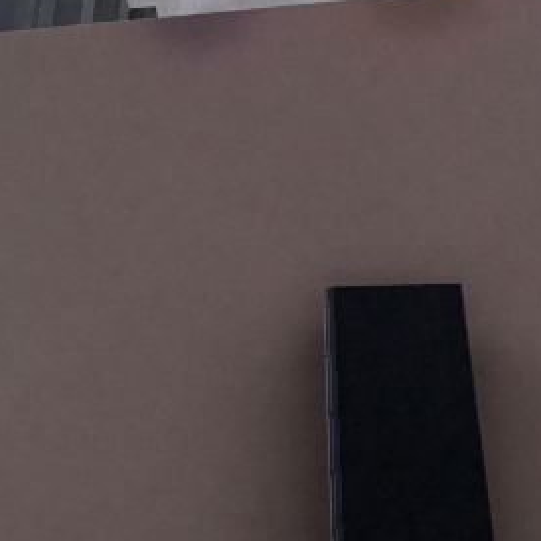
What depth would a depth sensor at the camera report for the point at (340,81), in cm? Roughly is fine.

The point at (340,81) sits about 28 centimetres away.

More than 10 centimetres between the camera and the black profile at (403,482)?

Yes

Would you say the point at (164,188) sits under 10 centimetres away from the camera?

No

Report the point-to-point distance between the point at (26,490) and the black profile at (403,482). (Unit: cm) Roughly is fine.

Roughly 11 centimetres.

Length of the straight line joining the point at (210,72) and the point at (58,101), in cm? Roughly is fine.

I'd say 6 centimetres.

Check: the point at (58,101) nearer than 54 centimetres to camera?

Yes

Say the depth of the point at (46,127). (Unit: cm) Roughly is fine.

Roughly 28 centimetres from the viewpoint.

